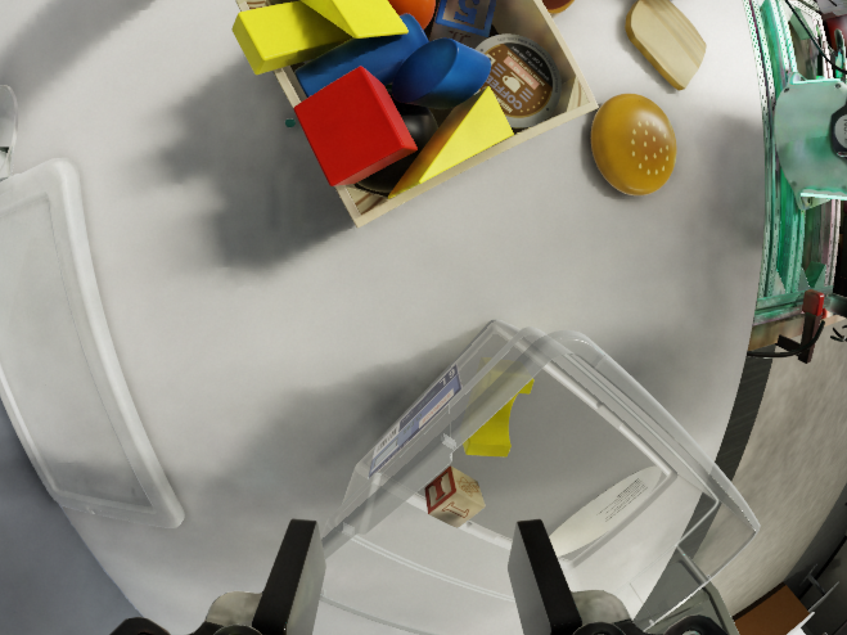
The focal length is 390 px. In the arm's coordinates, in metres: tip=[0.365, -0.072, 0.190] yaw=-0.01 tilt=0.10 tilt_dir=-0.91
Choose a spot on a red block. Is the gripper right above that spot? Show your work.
Red block: pixel (343, 143)
Spot straight below the gripper: (398, 336)
Gap right in the picture ≈ -0.023 m
Gap up in the picture ≈ 0.111 m
Picture right, in the arm's axes = (cos(yaw), sin(yaw)) = (cos(-0.01), sin(-0.01)) = (1.000, -0.010)
Picture up, in the arm's axes = (-sin(yaw), cos(yaw)) = (0.010, 1.000)
Move = gap right × picture right + gap up × picture up = -0.023 × (1.000, -0.010) + 0.111 × (0.010, 1.000) = (-0.022, 0.111) m
Target = tip + move = (0.365, -0.072) + (-0.022, 0.111) = (0.343, 0.039) m
Length of the move = √((-0.022)² + 0.111²) = 0.113 m
Lined up (within 0.02 m)? 0.113 ≥ 0.02, so no
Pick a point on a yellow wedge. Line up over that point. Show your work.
Yellow wedge: pixel (482, 109)
Spot straight below the gripper: (398, 336)
Gap right in the picture ≈ 0.036 m
Gap up in the picture ≈ 0.127 m
Picture right, in the arm's axes = (cos(yaw), sin(yaw)) = (cos(-0.01), sin(-0.01)) = (1.000, -0.010)
Picture up, in the arm's axes = (-sin(yaw), cos(yaw)) = (0.010, 1.000)
Move = gap right × picture right + gap up × picture up = 0.036 × (1.000, -0.010) + 0.127 × (0.010, 1.000) = (0.037, 0.127) m
Target = tip + move = (0.365, -0.072) + (0.037, 0.127) = (0.402, 0.055) m
Length of the move = √(0.037² + 0.127²) = 0.132 m
Lined up already (within 0.02 m)? 0.132 ≥ 0.02, so no
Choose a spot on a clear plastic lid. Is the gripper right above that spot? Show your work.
Clear plastic lid: pixel (36, 221)
Spot straight below the gripper: (398, 336)
Gap right in the picture ≈ -0.280 m
Gap up in the picture ≈ 0.091 m
Picture right, in the arm's axes = (cos(yaw), sin(yaw)) = (cos(-0.01), sin(-0.01)) = (1.000, -0.010)
Picture up, in the arm's axes = (-sin(yaw), cos(yaw)) = (0.010, 1.000)
Move = gap right × picture right + gap up × picture up = -0.280 × (1.000, -0.010) + 0.091 × (0.010, 1.000) = (-0.279, 0.094) m
Target = tip + move = (0.365, -0.072) + (-0.279, 0.094) = (0.086, 0.022) m
Length of the move = √((-0.279)² + 0.094²) = 0.294 m
Lined up (within 0.02 m)? 0.294 ≥ 0.02, so no
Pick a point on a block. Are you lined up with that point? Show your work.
Block: pixel (460, 489)
Spot straight below the gripper: (398, 336)
Gap right in the picture ≈ 0.041 m
Gap up in the picture ≈ -0.109 m
Picture right, in the arm's axes = (cos(yaw), sin(yaw)) = (cos(-0.01), sin(-0.01)) = (1.000, -0.010)
Picture up, in the arm's axes = (-sin(yaw), cos(yaw)) = (0.010, 1.000)
Move = gap right × picture right + gap up × picture up = 0.041 × (1.000, -0.010) + (-0.109) × (0.010, 1.000) = (0.040, -0.109) m
Target = tip + move = (0.365, -0.072) + (0.040, -0.109) = (0.405, -0.181) m
Length of the move = √(0.040² + (-0.109)²) = 0.116 m
Lined up (within 0.02 m)? 0.116 ≥ 0.02, so no
